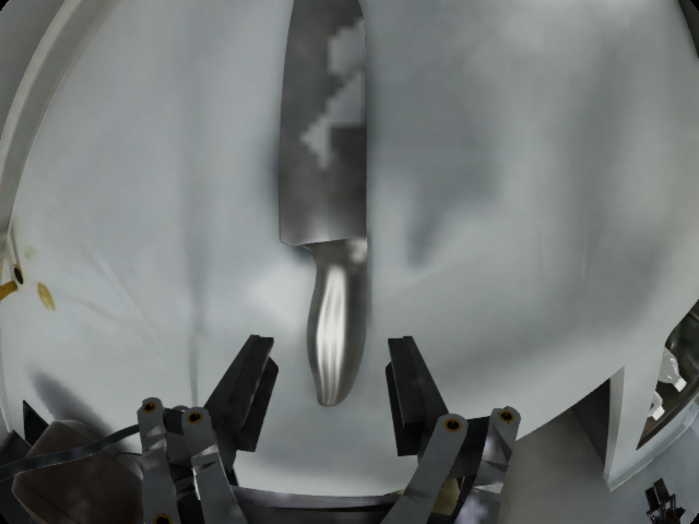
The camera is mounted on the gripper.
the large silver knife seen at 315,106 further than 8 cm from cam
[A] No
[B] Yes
[B]
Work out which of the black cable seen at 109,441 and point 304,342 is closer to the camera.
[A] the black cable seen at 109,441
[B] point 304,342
[A]
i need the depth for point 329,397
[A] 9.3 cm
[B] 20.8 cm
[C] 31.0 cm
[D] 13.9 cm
[B]
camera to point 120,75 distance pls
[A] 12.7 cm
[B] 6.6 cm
[A]
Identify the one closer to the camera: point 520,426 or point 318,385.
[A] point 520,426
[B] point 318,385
[B]
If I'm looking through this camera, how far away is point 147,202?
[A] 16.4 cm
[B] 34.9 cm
[A]
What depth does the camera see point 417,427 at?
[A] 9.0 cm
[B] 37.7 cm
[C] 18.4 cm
[A]
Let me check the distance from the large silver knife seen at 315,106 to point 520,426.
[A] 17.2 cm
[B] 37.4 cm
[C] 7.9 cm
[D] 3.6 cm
[B]
